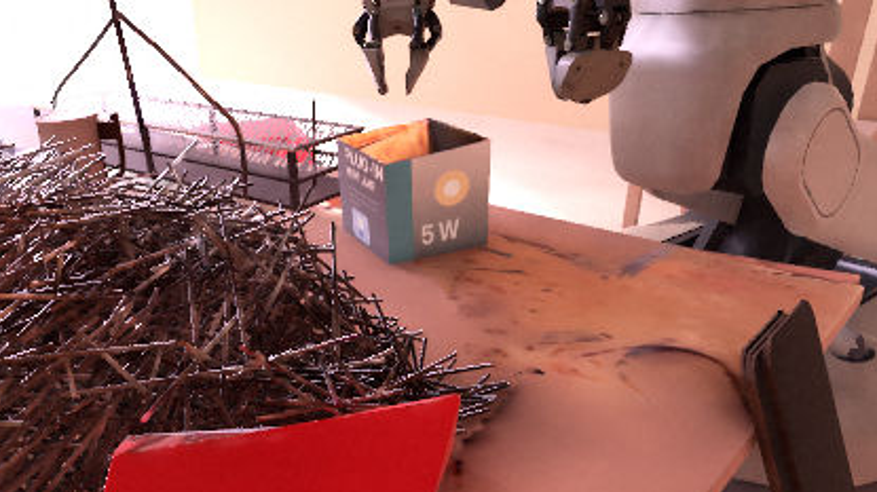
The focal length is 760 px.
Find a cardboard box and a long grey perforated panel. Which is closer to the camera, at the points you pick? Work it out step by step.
Cardboard box: pixel (440, 182), depth: about 79.4 cm
Long grey perforated panel: pixel (144, 148), depth: about 111.2 cm
Comparison: 79.4 < 111.2
Answer: cardboard box
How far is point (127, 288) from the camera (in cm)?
50.9
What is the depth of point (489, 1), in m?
0.52
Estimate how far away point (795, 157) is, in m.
0.81
